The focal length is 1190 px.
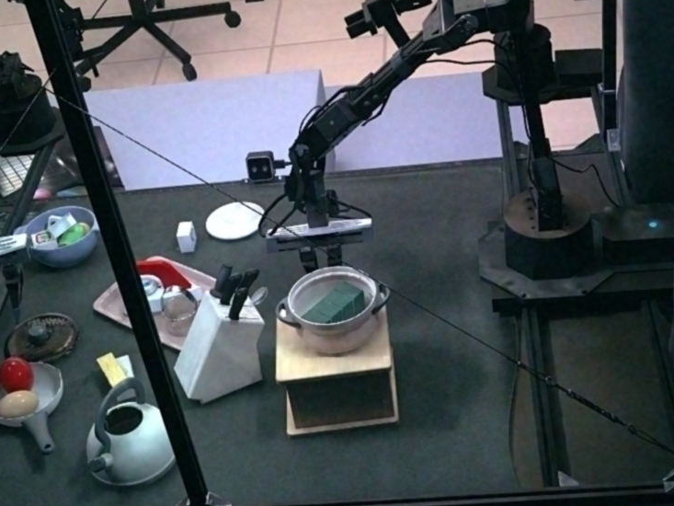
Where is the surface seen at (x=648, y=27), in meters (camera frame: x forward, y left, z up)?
(1.678, -0.439, 0.318)

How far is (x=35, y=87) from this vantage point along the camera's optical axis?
7.306ft

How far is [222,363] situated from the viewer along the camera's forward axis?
64.40 inches

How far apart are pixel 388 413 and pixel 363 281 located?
0.580 ft

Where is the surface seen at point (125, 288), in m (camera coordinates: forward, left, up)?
(1.252, 0.222, -0.037)

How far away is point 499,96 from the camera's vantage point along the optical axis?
2.143m

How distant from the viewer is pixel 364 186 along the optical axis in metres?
2.026

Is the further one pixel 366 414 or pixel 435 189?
pixel 435 189

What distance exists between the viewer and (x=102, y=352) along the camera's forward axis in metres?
1.784

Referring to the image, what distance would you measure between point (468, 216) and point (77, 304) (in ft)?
2.088

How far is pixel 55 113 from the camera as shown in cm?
232.0

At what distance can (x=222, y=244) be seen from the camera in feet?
6.410

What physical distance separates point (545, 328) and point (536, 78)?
0.604 metres

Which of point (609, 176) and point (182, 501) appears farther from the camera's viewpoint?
point (609, 176)

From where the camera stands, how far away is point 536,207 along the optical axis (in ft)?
5.493

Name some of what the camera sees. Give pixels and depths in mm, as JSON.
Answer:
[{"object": "dark round kitchenware", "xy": [57, 336], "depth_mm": 1808}, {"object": "knife block", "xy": [232, 349], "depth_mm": 1629}, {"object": "white kettle", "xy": [142, 451], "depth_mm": 1544}]

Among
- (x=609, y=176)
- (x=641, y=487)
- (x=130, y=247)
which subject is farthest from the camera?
(x=609, y=176)

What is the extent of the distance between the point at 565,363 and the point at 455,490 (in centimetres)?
26.4
